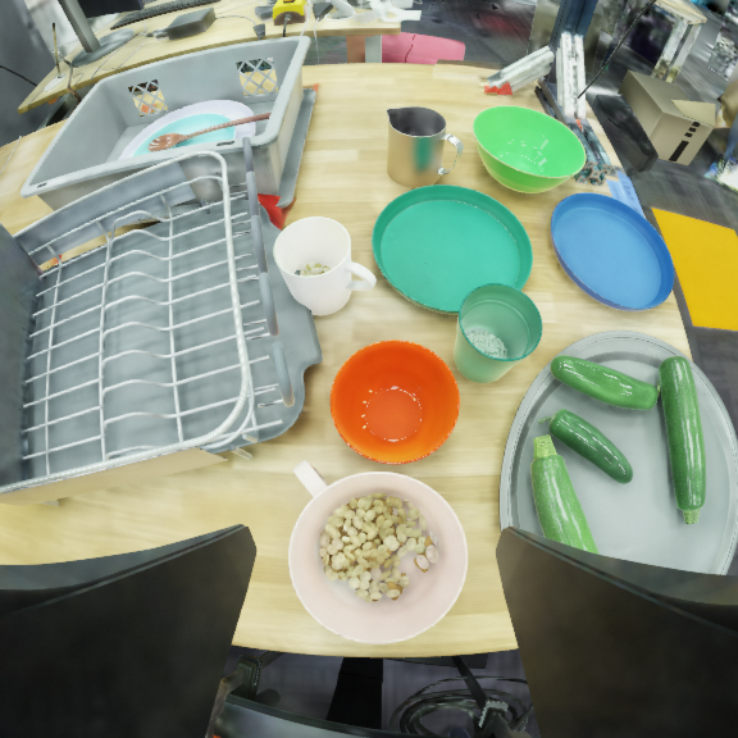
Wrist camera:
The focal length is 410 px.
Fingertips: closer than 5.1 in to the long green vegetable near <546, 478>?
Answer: Nope
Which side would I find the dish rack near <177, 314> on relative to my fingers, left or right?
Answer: left
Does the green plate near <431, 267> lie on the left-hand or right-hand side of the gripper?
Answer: right
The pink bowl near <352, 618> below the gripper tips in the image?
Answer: Yep
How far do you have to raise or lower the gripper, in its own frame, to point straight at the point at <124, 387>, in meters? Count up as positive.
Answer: -0.112
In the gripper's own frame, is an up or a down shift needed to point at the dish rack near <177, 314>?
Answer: down
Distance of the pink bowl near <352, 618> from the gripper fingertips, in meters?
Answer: 0.240
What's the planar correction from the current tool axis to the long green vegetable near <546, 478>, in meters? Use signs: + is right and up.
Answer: 0.144, -0.162
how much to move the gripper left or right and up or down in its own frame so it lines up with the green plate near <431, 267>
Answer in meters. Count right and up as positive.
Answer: 0.054, -0.038
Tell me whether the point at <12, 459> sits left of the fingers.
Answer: Yep
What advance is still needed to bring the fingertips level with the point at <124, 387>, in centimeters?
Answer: 24.3
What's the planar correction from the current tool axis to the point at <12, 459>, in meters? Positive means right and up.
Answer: -0.387, -0.140
